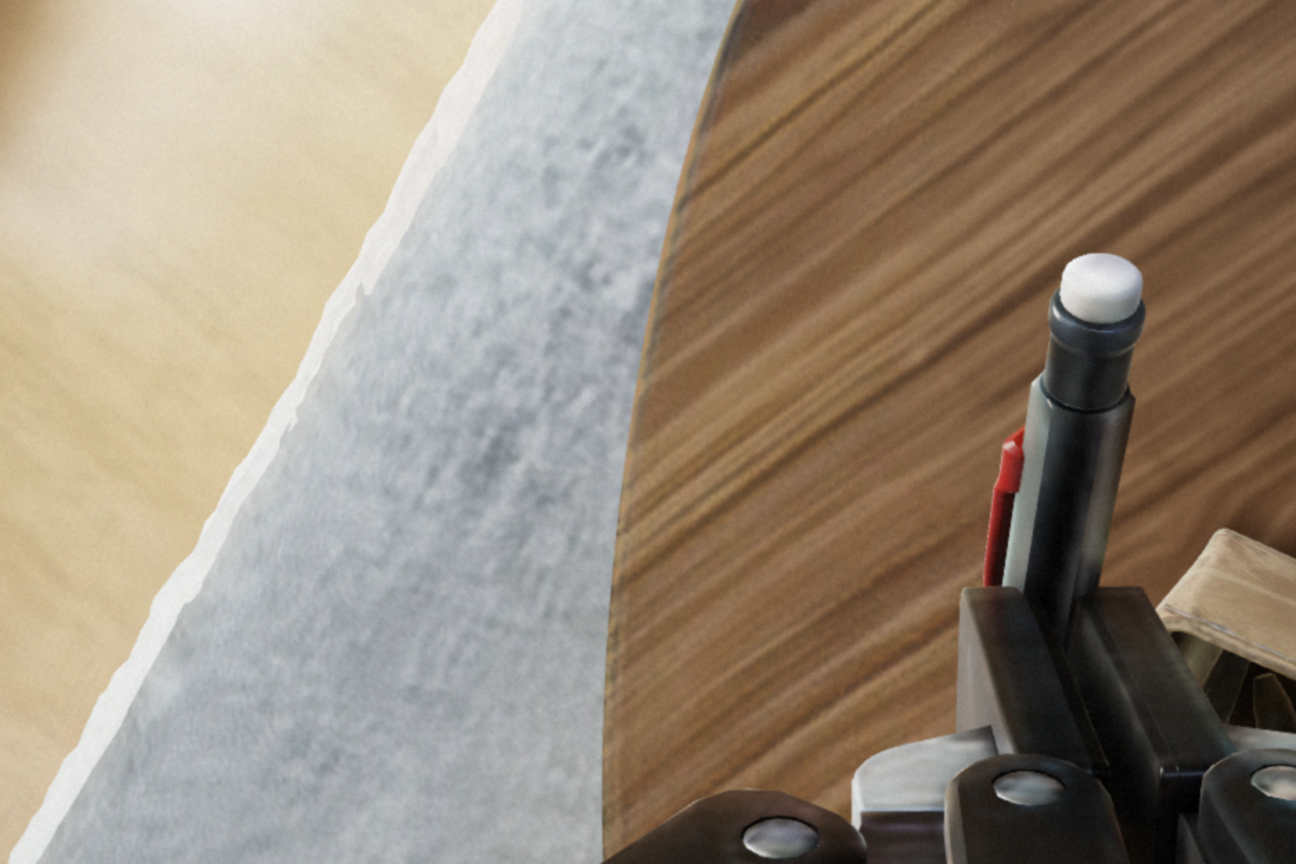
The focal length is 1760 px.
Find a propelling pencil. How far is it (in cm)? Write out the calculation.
Location: (1066, 418)
Endpoints: (1006, 439), (1122, 462)
Size in pixels = √((1122 - 1006)² + (462 - 439)²) = 118 px
Real size ≈ 1.0 cm
Depth = focal length · real size / size in pixels = 1760 · 1.0 / 118 = 14.9 cm
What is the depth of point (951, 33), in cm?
37.7
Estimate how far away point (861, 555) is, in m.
0.40
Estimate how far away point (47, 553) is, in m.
1.64
